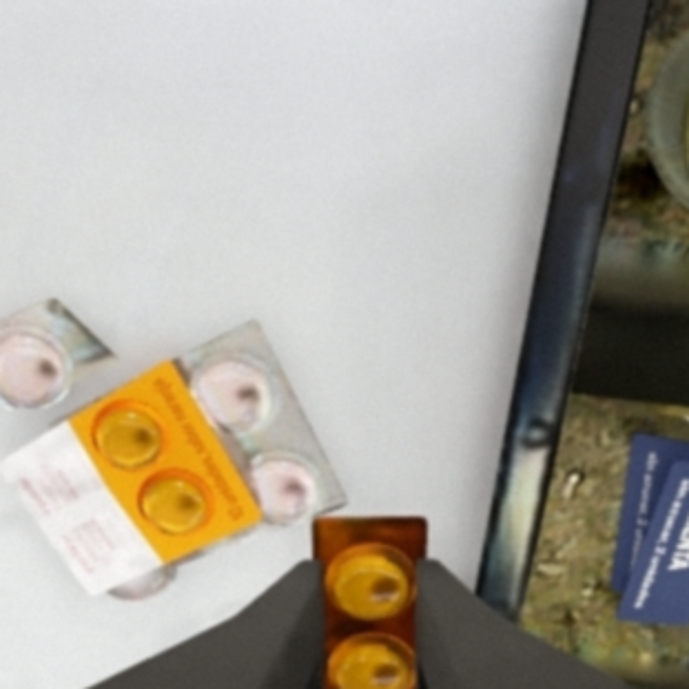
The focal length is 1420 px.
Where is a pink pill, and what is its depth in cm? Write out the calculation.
Location: (43, 366)
Edges: (13, 313), (66, 394)
Size in the image = √((66 − 13)² + (394 − 313)²) = 97 px
Actual size ≈ 1.5 cm
Distance = focal length × actual size ÷ size in the image = 1420 × 1.5 ÷ 97 = 22.0 cm
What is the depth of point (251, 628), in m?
0.144
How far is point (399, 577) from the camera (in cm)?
17.9
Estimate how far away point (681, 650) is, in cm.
25.2
